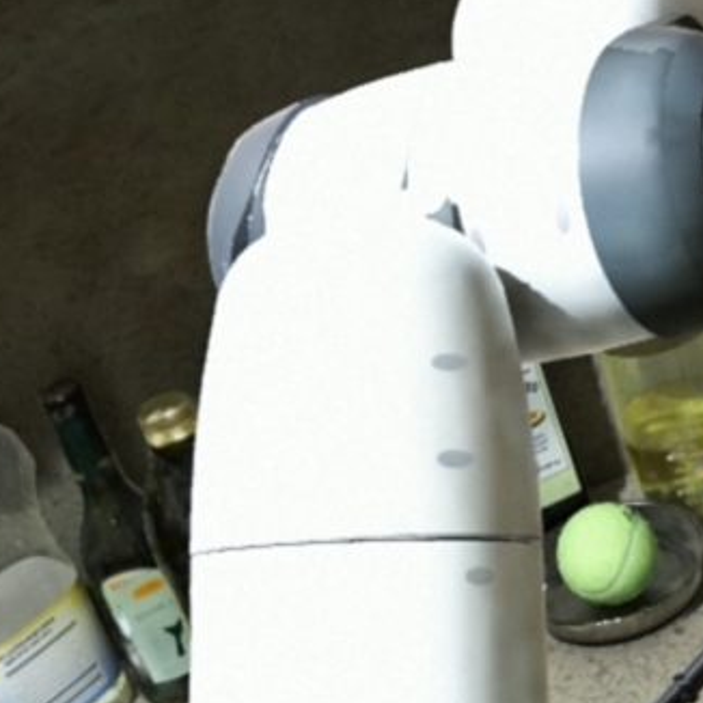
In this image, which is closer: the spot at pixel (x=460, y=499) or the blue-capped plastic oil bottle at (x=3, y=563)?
spot at pixel (x=460, y=499)
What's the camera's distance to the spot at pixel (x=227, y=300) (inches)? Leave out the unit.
28.7
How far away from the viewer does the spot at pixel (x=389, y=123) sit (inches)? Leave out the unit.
31.1
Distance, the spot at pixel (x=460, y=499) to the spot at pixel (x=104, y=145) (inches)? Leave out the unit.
34.2
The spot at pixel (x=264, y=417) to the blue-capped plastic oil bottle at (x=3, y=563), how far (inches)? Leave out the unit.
34.6
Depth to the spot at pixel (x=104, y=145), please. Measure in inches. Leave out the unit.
59.8
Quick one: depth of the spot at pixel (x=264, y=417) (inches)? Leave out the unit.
27.5
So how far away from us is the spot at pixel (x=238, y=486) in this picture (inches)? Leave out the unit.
27.6
